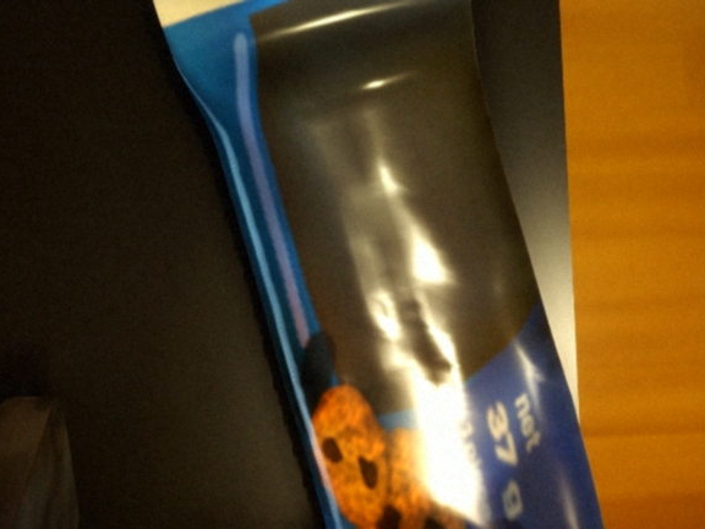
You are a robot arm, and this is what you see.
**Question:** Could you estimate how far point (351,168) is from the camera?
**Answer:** The camera is 16.7 cm from point (351,168).

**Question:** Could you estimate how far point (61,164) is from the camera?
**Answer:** The camera is 18.2 cm from point (61,164).

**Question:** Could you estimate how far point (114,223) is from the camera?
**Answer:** The camera is 18.2 cm from point (114,223).

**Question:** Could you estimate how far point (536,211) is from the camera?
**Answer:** The camera is 18.6 cm from point (536,211).

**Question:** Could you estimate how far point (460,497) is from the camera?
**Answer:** The camera is 16.6 cm from point (460,497).

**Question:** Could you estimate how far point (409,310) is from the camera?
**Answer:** The camera is 16.7 cm from point (409,310).

